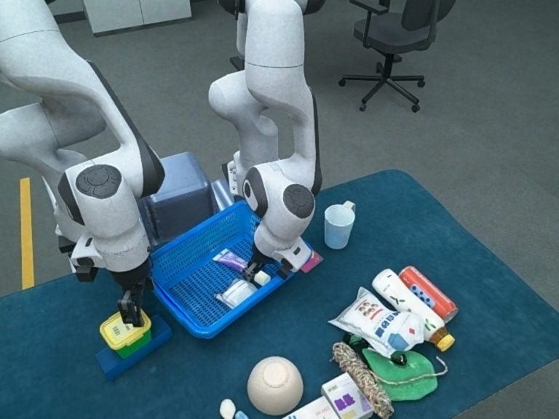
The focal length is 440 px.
Query: Let me check the distance from the white sugar bag @ (368, 311) to the blue basket @ (192, 326). (in centimetres)
Result: 40.3 cm
Query: Find the distance between the white bottle @ (433, 324) and the camera. (in centimetres)
Result: 97.7 cm
Query: Range to the blue box @ (116, 365), in centimetres?
Result: 93.0 cm
Query: camera to the white sugar bag @ (368, 311) distance pls
(in centimetres)
Result: 102.9 cm
Query: Depth of the blue basket @ (192, 326) from the viewer, in centimetres?
Result: 92.8 cm
Query: Length of the straight line joining the blue box @ (116, 365) and the white bottle @ (433, 324), in centimetres?
Result: 68.8 cm
Query: Am I right that the spot at (116, 359) is closer to the camera than the spot at (10, 62), or not? (yes/no)
Result: no
